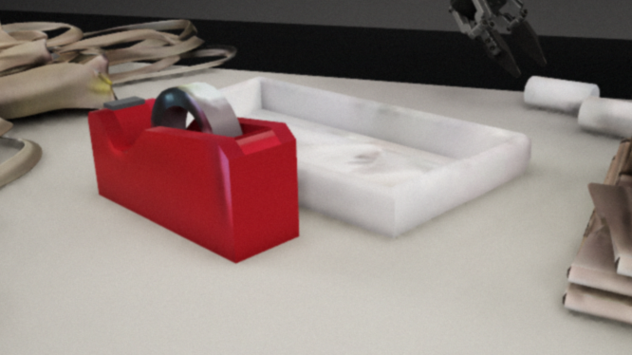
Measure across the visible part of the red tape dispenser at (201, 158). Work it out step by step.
True size: about 10.9 cm
Endpoints: (166, 228), (229, 103)
Size in pixels = sqrt((229 - 166)^2 + (228 - 103)^2) = 140 px
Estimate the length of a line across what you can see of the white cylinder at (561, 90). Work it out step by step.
True size: about 3.6 cm
Endpoints: (559, 110), (563, 79)
Size in pixels = sqrt((563 - 559)^2 + (110 - 79)^2) = 31 px
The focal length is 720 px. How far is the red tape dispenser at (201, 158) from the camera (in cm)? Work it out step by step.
Depth = focal length * true size / size in pixels = 720 * 10.9 / 140 = 56.1 cm
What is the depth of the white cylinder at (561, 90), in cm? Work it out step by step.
Depth = focal length * true size / size in pixels = 720 * 3.6 / 31 = 83.6 cm
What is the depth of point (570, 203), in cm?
58.7
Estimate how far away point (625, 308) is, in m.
0.413
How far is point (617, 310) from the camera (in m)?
0.414
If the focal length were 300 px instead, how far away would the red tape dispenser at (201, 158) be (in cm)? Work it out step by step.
Depth = focal length * true size / size in pixels = 300 * 10.9 / 140 = 23.4 cm
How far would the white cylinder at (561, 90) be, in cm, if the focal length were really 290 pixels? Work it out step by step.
Depth = focal length * true size / size in pixels = 290 * 3.6 / 31 = 33.7 cm
